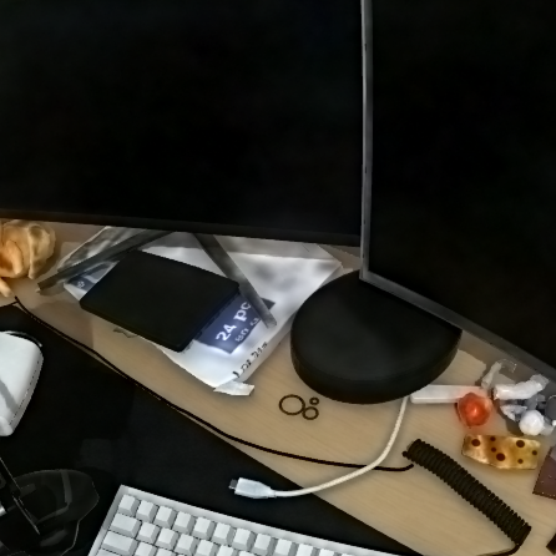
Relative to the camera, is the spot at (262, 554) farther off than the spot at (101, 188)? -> Nope.
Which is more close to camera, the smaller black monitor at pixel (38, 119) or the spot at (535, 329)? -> The spot at (535, 329).
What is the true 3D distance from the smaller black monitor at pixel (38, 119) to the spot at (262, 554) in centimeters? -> About 52.6 cm.
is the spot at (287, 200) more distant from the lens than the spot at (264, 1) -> Yep.
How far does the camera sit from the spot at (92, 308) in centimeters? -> About 76.0 cm.
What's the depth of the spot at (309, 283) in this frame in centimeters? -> About 79.9 cm.
